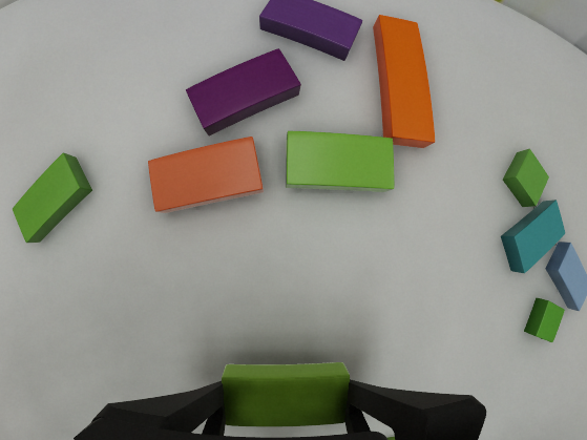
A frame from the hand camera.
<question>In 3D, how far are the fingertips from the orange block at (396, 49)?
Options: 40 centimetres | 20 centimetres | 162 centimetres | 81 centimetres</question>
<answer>20 centimetres</answer>
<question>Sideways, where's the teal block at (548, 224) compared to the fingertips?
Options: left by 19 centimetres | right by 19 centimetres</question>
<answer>right by 19 centimetres</answer>
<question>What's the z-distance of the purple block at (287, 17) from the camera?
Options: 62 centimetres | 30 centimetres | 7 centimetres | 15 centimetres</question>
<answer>15 centimetres</answer>
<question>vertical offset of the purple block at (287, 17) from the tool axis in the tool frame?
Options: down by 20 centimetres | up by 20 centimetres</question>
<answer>up by 20 centimetres</answer>
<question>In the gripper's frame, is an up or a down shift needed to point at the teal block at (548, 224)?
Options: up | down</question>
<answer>up</answer>
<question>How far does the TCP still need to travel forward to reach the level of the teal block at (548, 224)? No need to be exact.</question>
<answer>2 centimetres</answer>
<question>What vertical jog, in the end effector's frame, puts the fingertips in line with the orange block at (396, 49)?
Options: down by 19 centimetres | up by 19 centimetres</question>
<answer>up by 19 centimetres</answer>
